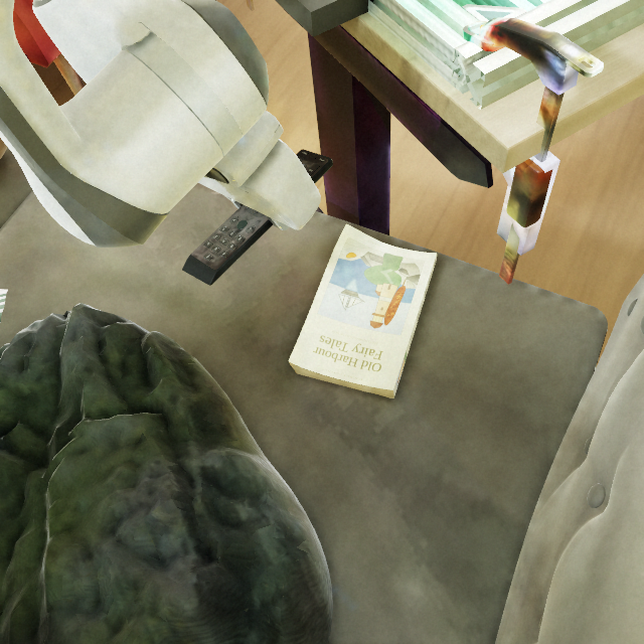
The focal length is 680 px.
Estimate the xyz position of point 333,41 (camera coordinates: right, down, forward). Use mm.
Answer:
(12, -296, 724)

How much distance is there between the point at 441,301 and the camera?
827 millimetres

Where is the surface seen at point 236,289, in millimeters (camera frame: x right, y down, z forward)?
(-108, -41, 867)

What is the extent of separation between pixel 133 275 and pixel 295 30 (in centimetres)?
121.1

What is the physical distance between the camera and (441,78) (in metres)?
0.589

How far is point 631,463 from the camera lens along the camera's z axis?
438 millimetres

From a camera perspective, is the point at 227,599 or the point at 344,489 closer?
the point at 227,599

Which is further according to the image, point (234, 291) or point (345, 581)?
point (234, 291)

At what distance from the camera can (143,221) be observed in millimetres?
459

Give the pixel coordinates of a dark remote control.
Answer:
(226, 254)

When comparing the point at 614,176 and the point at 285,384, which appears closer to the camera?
the point at 285,384

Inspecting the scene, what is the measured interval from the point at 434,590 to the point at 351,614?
0.270 ft

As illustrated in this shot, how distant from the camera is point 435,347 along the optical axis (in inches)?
31.26

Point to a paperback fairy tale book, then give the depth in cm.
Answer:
(358, 329), 80.2 cm

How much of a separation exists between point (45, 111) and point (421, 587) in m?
0.529

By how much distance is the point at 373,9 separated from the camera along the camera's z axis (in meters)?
0.633

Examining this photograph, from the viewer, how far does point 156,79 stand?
0.432m

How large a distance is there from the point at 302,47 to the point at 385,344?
1.277 meters

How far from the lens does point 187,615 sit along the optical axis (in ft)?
1.738
